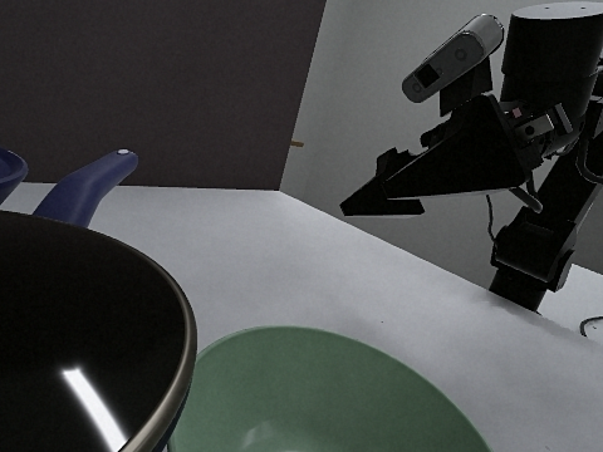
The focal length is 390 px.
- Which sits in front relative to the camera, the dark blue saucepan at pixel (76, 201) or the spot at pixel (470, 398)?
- The dark blue saucepan at pixel (76, 201).
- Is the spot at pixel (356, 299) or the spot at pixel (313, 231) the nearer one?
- The spot at pixel (356, 299).
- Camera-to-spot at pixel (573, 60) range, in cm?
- 27.8 centimetres.
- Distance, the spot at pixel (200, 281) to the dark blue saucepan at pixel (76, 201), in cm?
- 15.0 centimetres.
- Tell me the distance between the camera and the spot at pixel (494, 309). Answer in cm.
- 46.8 centimetres.
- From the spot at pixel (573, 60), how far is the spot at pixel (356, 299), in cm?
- 25.7 centimetres.
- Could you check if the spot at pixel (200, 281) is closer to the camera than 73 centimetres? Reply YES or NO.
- YES.
